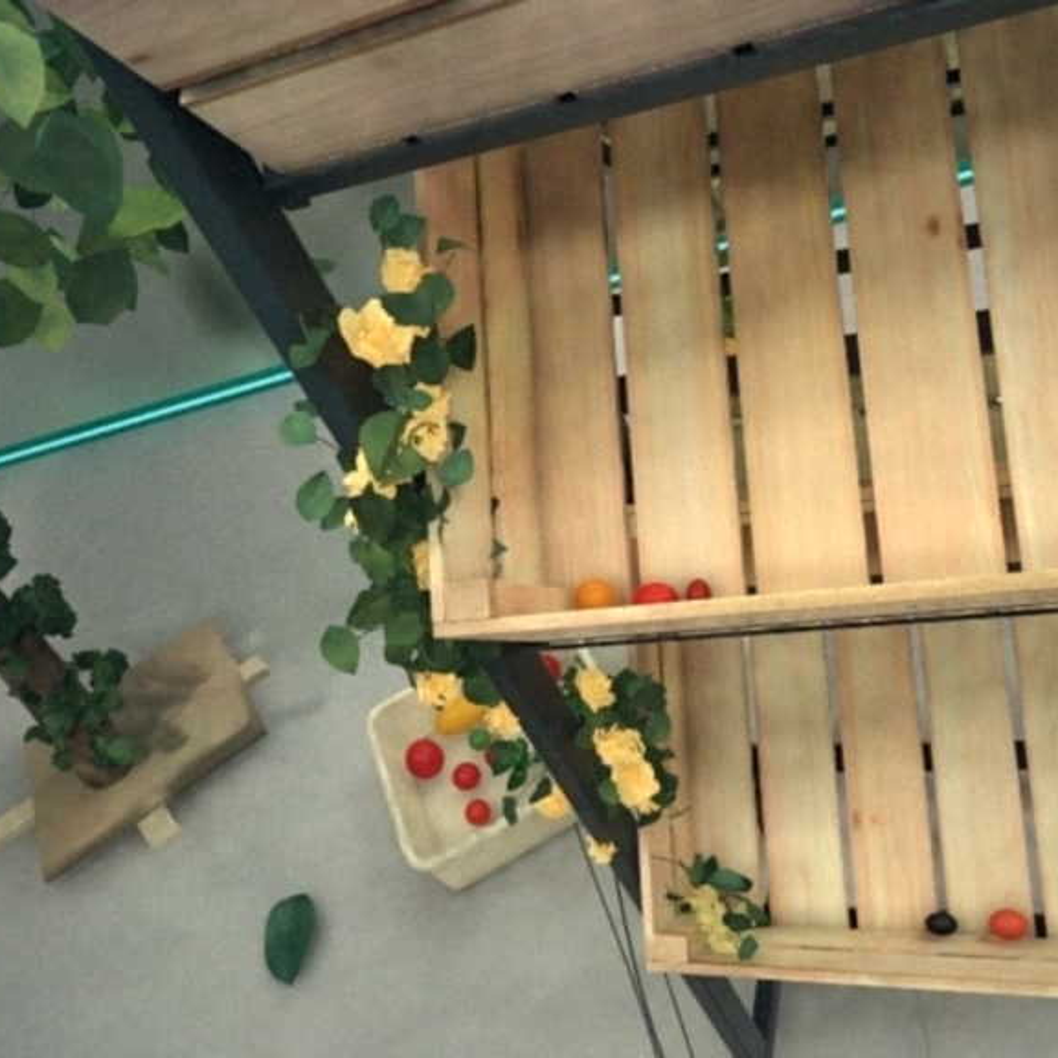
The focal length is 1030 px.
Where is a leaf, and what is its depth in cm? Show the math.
Position in the image: (291, 930)
Endpoints: (272, 975), (300, 894)
Size in the image = √((300 − 272)² + (975 − 894)²) = 86 px
Real size ≈ 12.5 cm
Distance = focal length × real size ÷ size in the image = 1030 × 12.5 ÷ 86 = 149.7 cm
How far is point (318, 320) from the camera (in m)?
0.51
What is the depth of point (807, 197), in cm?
63.1
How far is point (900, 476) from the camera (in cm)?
59.0
